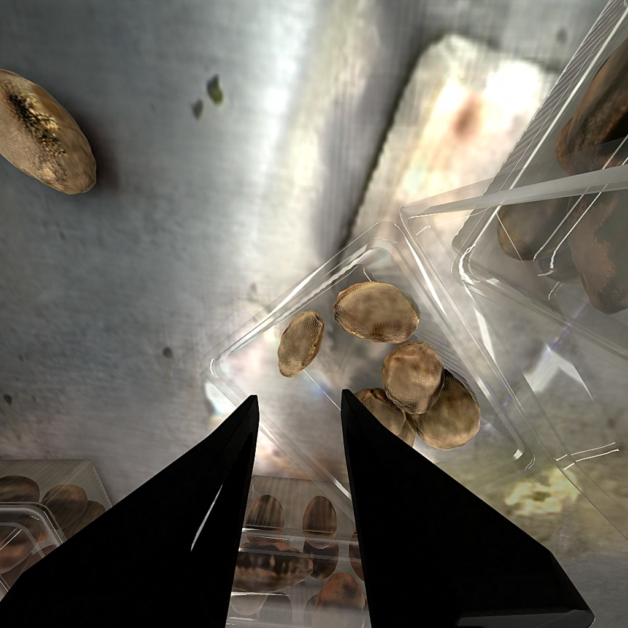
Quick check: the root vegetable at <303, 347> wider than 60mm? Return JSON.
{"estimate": false}
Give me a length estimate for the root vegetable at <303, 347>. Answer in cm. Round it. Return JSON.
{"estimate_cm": 4}
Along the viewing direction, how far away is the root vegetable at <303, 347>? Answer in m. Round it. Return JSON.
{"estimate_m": 0.14}
